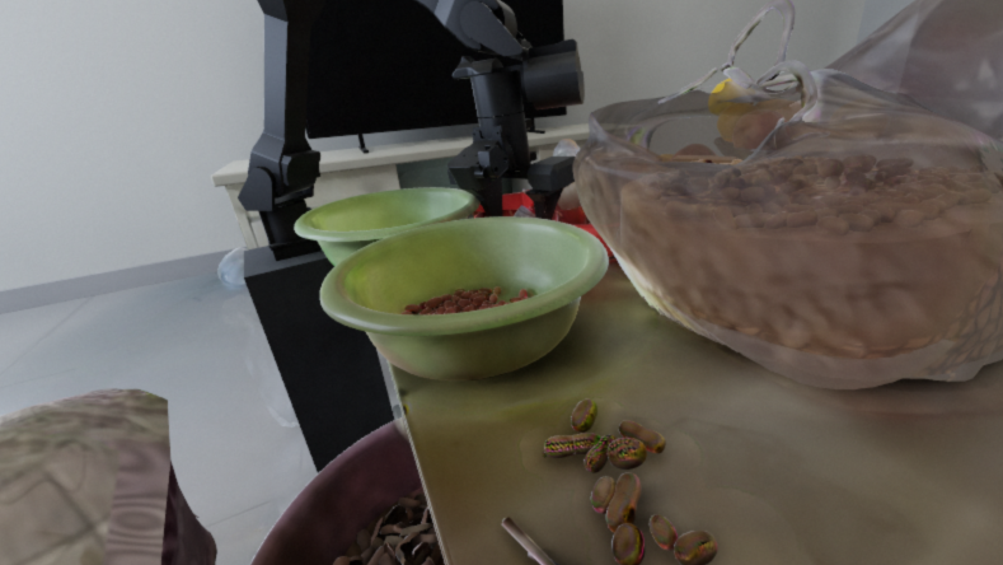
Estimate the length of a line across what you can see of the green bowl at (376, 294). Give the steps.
Actual size ≈ 18.5 cm
Edge pixels: (323, 309), (587, 291)
Size in the image = √((587 - 323)² + (309 - 291)²) = 265 px
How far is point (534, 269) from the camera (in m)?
0.449
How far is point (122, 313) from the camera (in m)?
1.498
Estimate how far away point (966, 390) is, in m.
0.280
